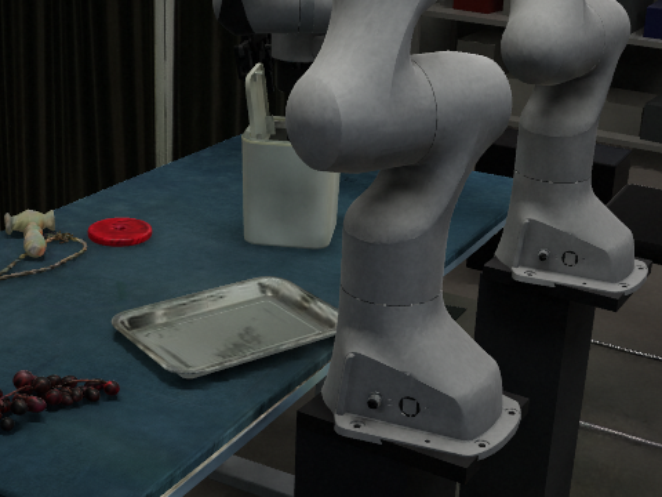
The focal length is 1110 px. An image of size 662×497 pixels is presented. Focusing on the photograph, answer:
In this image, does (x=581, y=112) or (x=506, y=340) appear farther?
(x=506, y=340)

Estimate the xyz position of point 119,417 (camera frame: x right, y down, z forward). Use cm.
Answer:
(-23.0, 18.4, 121.5)

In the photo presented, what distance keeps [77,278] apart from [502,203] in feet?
2.467

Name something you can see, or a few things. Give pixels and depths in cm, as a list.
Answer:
- silver metal tray [202, 329]: 141.7 cm
- cream toy hammer [28, 224]: 167.4 cm
- white bin [269, 196]: 165.9 cm
- red disc [141, 232]: 168.9 cm

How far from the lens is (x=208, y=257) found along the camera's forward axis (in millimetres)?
1642

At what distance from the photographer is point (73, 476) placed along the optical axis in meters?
1.108

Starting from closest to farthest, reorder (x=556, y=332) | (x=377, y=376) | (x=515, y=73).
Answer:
(x=377, y=376), (x=515, y=73), (x=556, y=332)

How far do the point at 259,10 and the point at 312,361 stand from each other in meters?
0.475

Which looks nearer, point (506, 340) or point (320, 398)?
point (320, 398)

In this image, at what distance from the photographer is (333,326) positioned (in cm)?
143.0

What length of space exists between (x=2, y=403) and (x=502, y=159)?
234.9 cm

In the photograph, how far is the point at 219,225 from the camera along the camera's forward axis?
176.5 cm

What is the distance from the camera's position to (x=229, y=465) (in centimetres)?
236.8

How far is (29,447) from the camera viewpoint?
1.154 meters

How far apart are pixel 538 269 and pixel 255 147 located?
448 millimetres

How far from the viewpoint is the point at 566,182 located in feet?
5.081

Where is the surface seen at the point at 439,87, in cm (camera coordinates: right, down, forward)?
(10.6, -15.8, 108.4)

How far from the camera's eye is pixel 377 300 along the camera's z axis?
1146 millimetres
